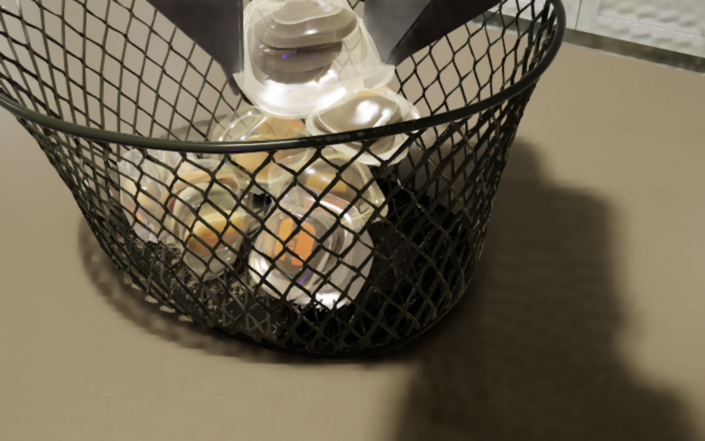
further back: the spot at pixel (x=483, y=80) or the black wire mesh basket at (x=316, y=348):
the spot at pixel (x=483, y=80)
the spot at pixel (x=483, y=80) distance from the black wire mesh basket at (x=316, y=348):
23.5 centimetres
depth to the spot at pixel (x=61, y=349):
28.1 centimetres
